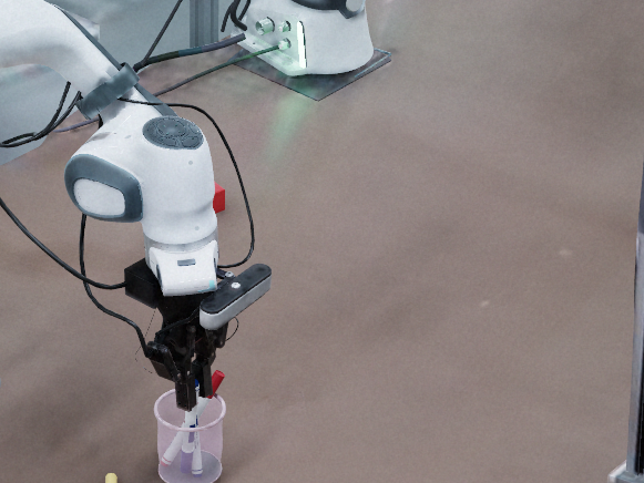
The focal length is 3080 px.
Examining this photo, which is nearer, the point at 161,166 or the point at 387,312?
the point at 161,166

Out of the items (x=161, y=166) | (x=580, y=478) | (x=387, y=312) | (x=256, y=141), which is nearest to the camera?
(x=161, y=166)

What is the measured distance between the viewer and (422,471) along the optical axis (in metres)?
3.854

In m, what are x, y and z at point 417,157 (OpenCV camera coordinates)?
(0.138, -0.121, 4.462)

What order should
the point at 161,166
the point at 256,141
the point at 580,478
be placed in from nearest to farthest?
the point at 161,166
the point at 580,478
the point at 256,141

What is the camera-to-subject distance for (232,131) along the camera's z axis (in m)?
4.518

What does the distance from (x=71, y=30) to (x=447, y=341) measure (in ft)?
2.459

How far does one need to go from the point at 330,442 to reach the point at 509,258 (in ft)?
1.590

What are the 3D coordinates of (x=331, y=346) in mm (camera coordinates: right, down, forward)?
(13, 139, 4074)

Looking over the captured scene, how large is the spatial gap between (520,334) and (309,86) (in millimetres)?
688

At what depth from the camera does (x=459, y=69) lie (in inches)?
183.88

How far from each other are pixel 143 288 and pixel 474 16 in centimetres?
129.8

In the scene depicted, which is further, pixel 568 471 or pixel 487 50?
pixel 487 50

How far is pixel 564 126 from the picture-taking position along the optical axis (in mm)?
4536

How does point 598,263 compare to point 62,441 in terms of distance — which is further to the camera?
point 598,263

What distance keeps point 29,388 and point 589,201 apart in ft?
2.899

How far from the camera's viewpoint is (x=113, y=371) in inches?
158.38

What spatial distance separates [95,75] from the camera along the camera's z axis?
12.016ft

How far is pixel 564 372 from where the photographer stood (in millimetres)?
4030

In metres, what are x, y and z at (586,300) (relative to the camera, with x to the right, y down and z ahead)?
(0.358, 0.080, 4.166)

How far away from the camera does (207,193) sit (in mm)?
3579

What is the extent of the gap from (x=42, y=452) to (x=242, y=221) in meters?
0.583

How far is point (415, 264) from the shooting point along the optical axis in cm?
423.5
